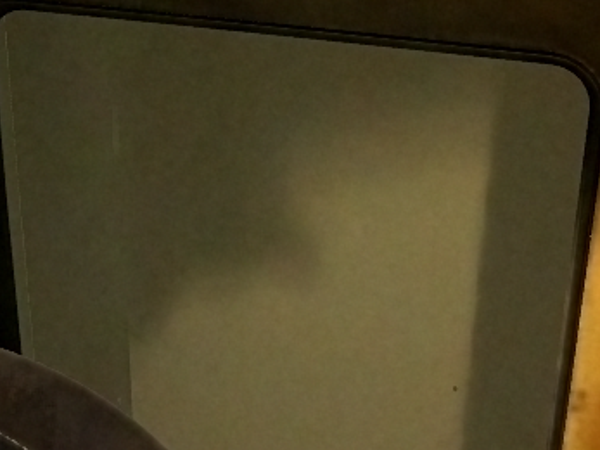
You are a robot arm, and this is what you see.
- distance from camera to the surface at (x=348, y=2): 22.5 centimetres.
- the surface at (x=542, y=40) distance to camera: 21.7 centimetres.
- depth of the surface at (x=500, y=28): 21.8 centimetres.
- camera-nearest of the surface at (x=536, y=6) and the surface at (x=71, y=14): The surface at (x=536, y=6).
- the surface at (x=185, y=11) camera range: 23.6 centimetres.
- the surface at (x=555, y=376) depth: 24.7 centimetres.
